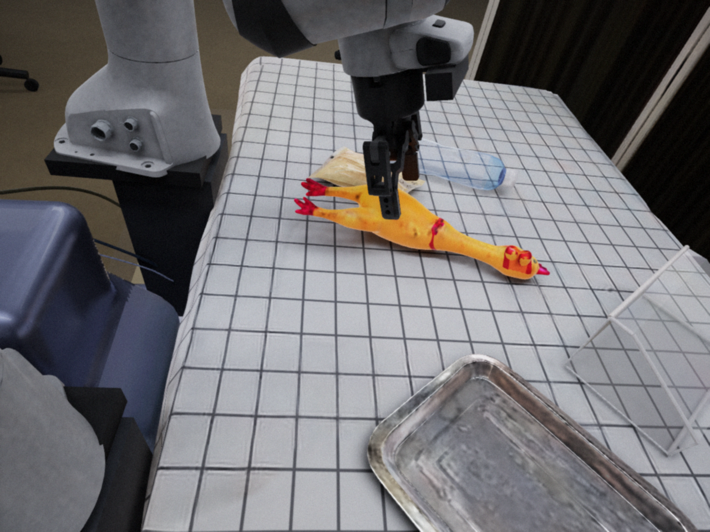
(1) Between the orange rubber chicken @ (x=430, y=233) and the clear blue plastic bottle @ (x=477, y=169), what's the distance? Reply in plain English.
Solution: Approximately 0.187 meters.
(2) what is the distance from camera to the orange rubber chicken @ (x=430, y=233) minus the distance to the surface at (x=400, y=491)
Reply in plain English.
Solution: Roughly 0.196 meters.
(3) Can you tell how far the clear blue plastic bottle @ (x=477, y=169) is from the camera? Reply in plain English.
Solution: Close to 0.675 meters.
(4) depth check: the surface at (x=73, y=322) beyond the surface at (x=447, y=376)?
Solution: Yep.
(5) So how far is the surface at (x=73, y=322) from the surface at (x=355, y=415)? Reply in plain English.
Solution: Close to 0.356 meters.
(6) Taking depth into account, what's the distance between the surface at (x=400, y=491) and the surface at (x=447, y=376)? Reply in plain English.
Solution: Approximately 0.124 meters.
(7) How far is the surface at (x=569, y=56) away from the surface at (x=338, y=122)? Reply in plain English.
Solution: Roughly 0.836 meters in a straight line.
